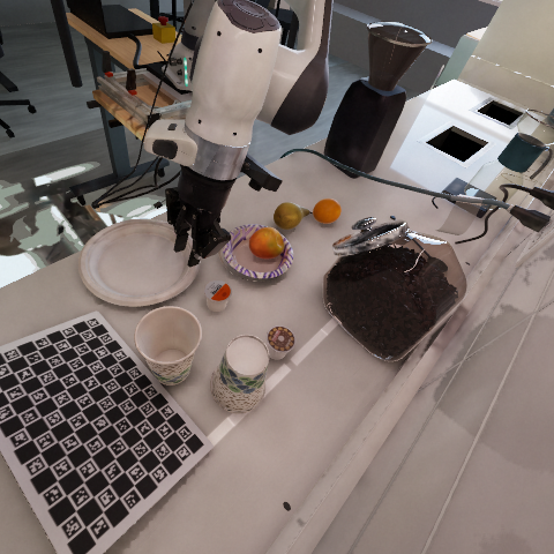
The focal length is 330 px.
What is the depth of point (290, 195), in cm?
86.8
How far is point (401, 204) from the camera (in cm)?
91.3
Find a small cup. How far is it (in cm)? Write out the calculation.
Location: (284, 339)
Endpoints: (281, 325), (281, 358)
Apparent size = 358 - 325 = 33 px
Real size ≈ 5.5 cm
Distance from the camera = focal length · real size / apparent size = 330 · 5.5 / 33 = 55.0 cm
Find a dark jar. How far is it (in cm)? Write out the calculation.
Location: (356, 287)
Endpoints: (347, 331), (440, 238)
Apparent size = √((440 - 347)² + (331 - 238)²) = 132 px
Real size ≈ 22.0 cm
Distance from the camera = focal length · real size / apparent size = 330 · 22.0 / 132 = 55.0 cm
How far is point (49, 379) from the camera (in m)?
0.455
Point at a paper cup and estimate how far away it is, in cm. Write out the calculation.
Location: (159, 346)
Endpoints: (153, 374), (178, 307)
Apparent size = √((178 - 153)² + (374 - 307)²) = 72 px
Real size ≈ 10.4 cm
Distance from the camera = focal length · real size / apparent size = 330 · 10.4 / 72 = 47.7 cm
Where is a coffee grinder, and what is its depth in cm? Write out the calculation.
Location: (353, 137)
Endpoints: (347, 89), (401, 111)
Apparent size = √((401 - 347)² + (111 - 89)²) = 58 px
Real size ≈ 15.1 cm
Distance from the camera = focal length · real size / apparent size = 330 · 15.1 / 58 = 85.9 cm
